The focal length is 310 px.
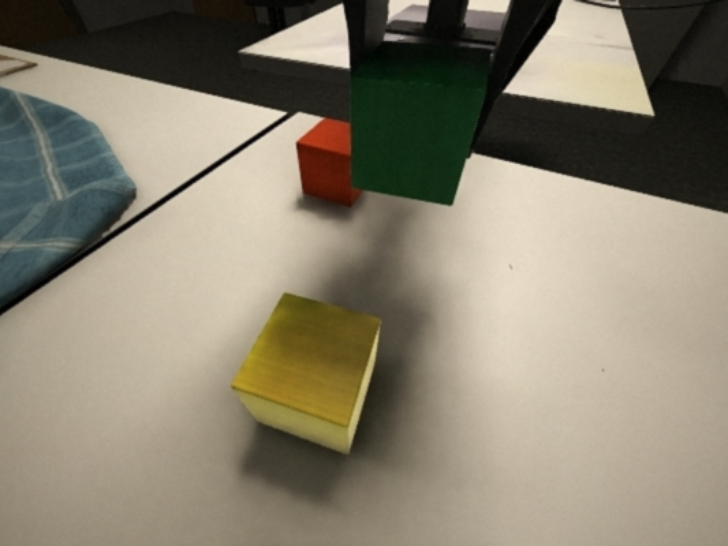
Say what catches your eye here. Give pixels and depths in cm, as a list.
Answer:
- green block [400, 128]: 12.8 cm
- yellow block [331, 356]: 13.3 cm

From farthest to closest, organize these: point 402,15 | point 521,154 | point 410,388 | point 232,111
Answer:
1. point 521,154
2. point 402,15
3. point 232,111
4. point 410,388

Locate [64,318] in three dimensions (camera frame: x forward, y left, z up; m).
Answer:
(0.195, 0.196, -0.030)

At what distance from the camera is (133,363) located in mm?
178

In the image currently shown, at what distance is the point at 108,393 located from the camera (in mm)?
166

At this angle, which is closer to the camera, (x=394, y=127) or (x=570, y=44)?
(x=394, y=127)

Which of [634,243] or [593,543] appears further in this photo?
[634,243]

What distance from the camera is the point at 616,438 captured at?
0.541 feet

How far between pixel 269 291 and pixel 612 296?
23.7 cm

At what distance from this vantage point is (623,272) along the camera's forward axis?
0.239m

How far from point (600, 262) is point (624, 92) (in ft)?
1.139

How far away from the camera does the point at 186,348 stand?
18.5cm

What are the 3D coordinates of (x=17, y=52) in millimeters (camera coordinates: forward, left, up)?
(542, 637, 404)

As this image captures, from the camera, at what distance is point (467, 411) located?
170 mm

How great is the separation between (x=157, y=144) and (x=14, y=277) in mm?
207

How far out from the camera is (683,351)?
19.9 cm

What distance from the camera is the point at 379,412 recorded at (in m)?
0.167

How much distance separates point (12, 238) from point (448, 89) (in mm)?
316
